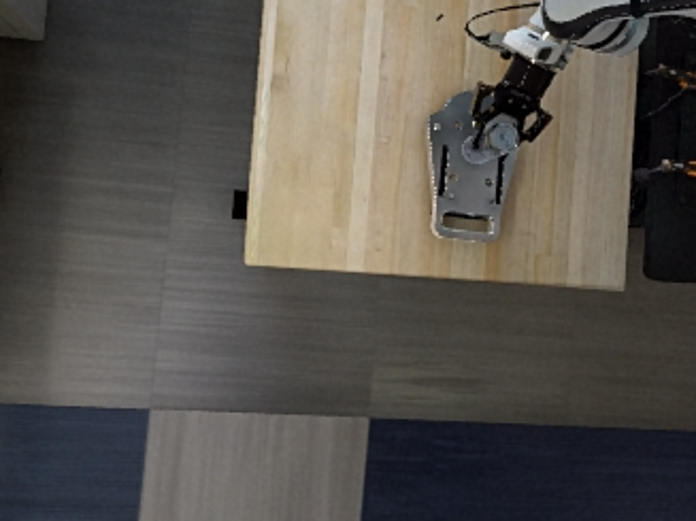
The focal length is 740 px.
Comparing the spot at pixel (69, 511) and the spot at pixel (439, 207), the more distant object is the spot at pixel (69, 511).
The silver metal platform seen at (441, 132) sits 4.5 ft from the camera.
The distance from the camera to the spot at pixel (477, 317) is 7.4 ft.
A straight line from the spot at pixel (367, 356) to the silver metal platform seen at (441, 132) would be 3.2 ft long.
From the viewpoint of this photo, the spot at pixel (416, 505) is 7.4 ft away.
